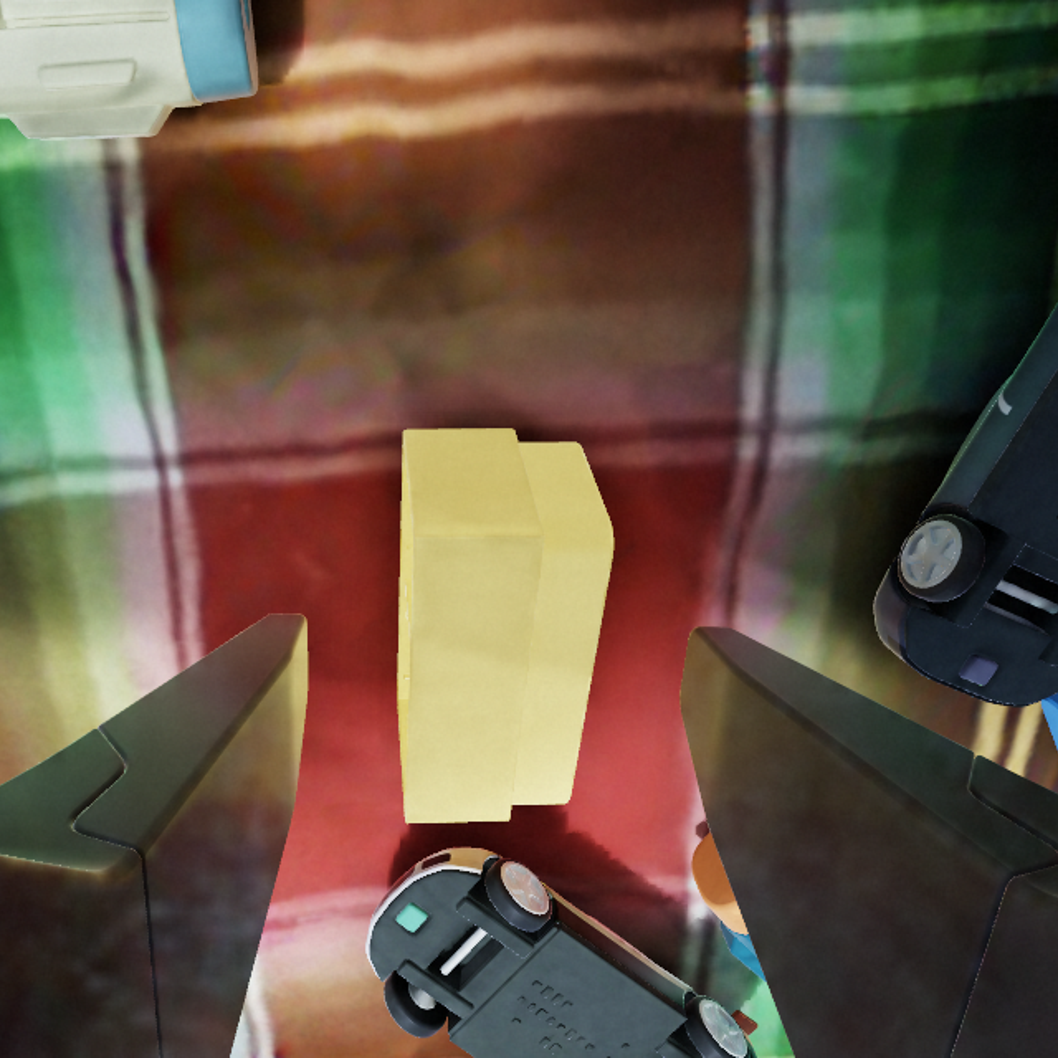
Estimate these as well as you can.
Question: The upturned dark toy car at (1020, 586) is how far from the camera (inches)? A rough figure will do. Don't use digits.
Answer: five inches

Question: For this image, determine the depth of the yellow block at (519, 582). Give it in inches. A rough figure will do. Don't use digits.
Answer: four inches

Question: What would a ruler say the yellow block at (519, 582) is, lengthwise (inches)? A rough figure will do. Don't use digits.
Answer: two inches

